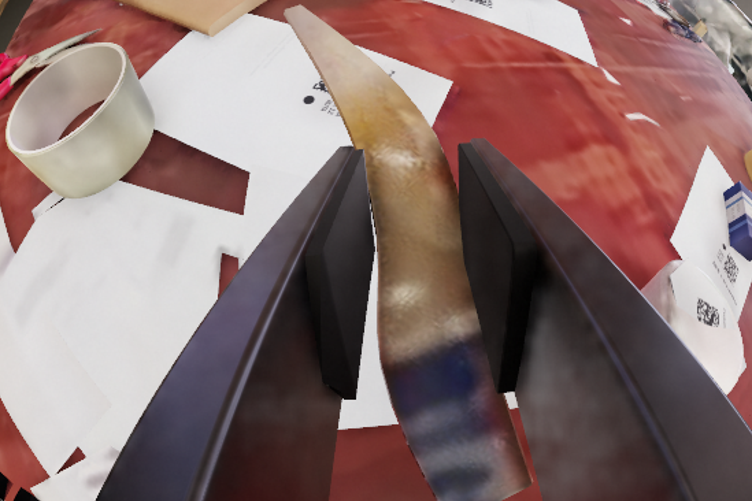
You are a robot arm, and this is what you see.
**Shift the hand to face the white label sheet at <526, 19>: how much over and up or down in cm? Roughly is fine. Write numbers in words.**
Right by thirteen centimetres, then up by eight centimetres

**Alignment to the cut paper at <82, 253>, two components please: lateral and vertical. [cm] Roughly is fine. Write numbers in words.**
Left by eighteen centimetres, then down by four centimetres

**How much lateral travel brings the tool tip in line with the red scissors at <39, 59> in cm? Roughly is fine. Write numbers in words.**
Left by thirty-two centimetres

